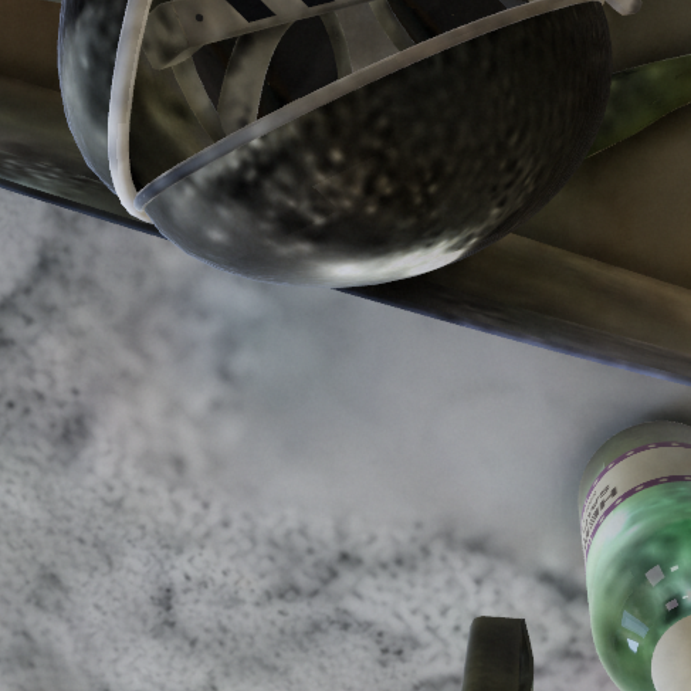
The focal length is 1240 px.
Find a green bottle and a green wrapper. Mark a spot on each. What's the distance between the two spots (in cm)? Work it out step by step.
Green bottle: pixel (656, 600), depth ≈ 26.7 cm
Green wrapper: pixel (650, 94), depth ≈ 33.5 cm
Offset across the image ≈ 12.6 cm
Depth offset = 33.5 - 26.7 = 6.8 cm
Straight-line distance = sqrt(offset across the image^2 + depth offset^2) = sqrt(12.6^2 + 6.8^2) = 14.3 cm
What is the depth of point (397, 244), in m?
0.205
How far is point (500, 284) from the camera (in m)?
0.284
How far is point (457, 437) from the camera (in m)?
0.372
